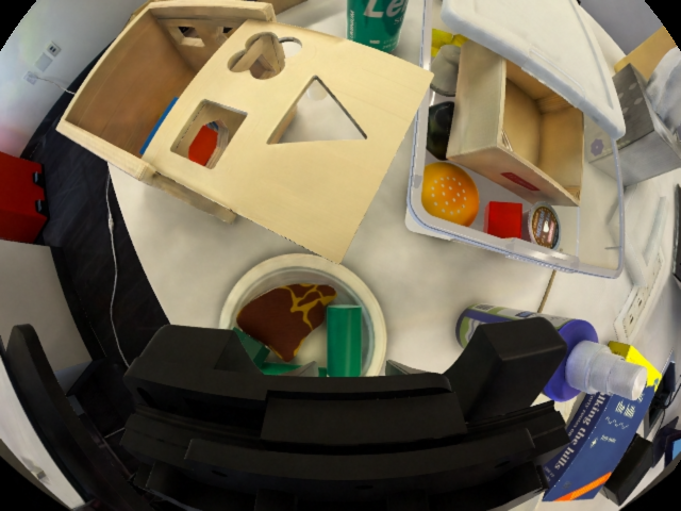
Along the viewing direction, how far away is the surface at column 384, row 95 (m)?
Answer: 0.13 m
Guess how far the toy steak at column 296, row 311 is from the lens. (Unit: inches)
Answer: 9 in
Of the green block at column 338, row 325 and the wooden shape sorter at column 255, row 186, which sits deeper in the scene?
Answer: The green block
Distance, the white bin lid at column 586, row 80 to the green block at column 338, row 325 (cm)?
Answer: 32 cm
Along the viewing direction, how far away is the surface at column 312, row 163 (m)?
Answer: 0.12 m
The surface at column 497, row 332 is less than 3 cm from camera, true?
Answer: No
